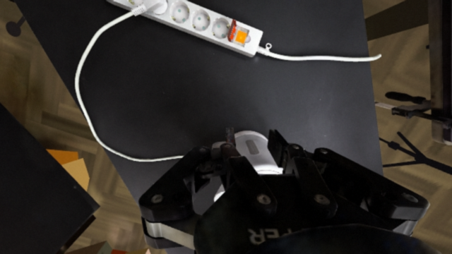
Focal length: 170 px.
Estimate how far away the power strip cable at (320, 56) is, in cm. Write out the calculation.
Real span ≈ 25.5 cm
Opposite edges: (269, 55), (378, 58)
Span in the image = sqrt((378 - 269)^2 + (58 - 55)^2) = 109 px
Distance = focal length * real span / span in the image = 170 * 25.5 / 109 = 39.8 cm
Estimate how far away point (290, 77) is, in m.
0.402
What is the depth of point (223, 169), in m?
0.124
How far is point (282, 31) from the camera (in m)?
0.375
